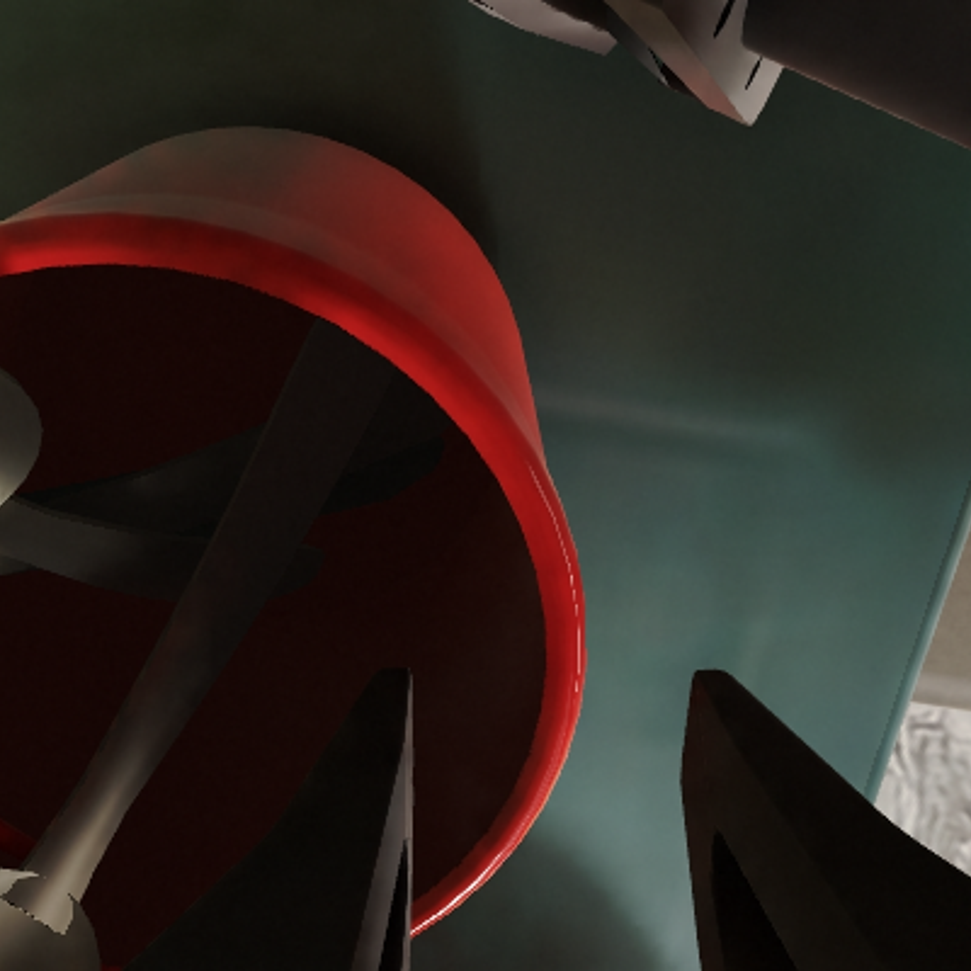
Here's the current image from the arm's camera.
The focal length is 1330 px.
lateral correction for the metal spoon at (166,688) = 4 centimetres to the left
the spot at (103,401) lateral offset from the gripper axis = 6 centimetres to the left
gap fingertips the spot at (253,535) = 5 centimetres
